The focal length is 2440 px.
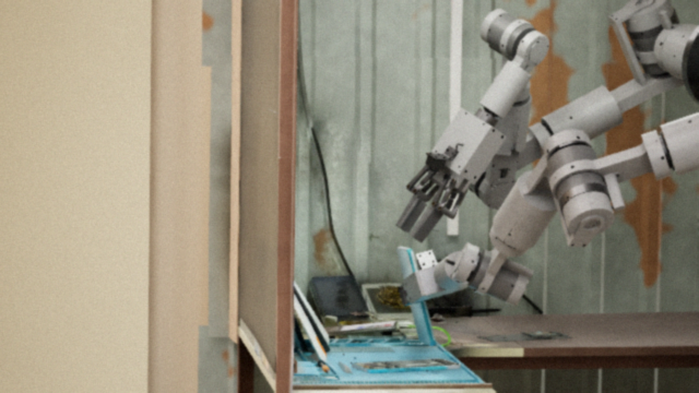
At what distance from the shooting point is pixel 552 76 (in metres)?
4.459

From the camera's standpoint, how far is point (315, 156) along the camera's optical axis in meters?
4.342

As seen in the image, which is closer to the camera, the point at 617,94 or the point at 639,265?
the point at 617,94

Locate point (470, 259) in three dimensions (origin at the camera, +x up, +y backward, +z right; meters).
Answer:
(-0.092, -3.551, 0.176)

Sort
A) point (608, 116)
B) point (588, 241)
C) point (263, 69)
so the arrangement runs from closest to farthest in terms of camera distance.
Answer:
point (588, 241) < point (263, 69) < point (608, 116)

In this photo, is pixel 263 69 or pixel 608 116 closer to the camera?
pixel 263 69

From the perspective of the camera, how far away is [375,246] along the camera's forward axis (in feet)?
14.381

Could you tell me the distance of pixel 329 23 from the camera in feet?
14.237

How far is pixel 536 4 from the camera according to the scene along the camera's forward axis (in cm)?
443.1

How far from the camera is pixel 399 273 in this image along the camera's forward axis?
4399 mm

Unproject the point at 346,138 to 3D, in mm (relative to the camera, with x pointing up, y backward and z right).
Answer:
(104, -4355, -5)

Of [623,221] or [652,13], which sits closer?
[652,13]

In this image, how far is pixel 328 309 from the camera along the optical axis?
4228 mm

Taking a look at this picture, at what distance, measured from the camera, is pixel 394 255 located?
14.416 ft

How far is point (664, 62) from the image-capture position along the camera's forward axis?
13.355 ft

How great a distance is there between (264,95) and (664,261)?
105.7 cm

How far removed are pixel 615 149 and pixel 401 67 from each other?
44.5 cm

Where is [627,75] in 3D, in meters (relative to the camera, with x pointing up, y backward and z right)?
(0.223, -4.499, 0.513)

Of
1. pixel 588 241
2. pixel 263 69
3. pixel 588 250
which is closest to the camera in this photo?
pixel 588 241

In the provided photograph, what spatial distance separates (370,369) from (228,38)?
84.4cm

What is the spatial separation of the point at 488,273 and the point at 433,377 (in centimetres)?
22.0

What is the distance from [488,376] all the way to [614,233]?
0.355 m

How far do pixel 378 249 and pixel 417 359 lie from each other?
605mm
